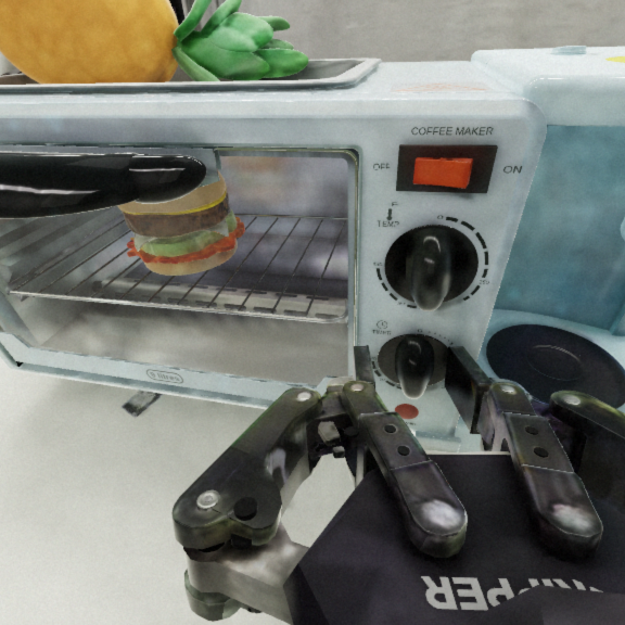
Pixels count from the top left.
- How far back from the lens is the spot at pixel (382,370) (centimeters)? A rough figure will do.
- Around 19 cm.
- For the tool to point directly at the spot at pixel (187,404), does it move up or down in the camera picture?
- Down.
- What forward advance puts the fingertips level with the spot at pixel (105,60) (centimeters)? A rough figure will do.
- Around 7 cm.
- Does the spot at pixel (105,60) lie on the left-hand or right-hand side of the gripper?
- Left.
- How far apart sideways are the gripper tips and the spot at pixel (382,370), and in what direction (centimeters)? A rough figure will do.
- 1 cm to the left.
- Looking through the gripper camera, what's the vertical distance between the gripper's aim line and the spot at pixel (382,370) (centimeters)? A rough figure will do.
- 1 cm down.
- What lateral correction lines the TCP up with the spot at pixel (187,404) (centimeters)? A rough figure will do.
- 15 cm to the left.
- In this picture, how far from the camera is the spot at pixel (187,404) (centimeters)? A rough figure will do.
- Around 27 cm.
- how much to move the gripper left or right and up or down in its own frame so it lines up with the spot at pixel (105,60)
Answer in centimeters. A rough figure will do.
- 16 cm to the left, 15 cm up.
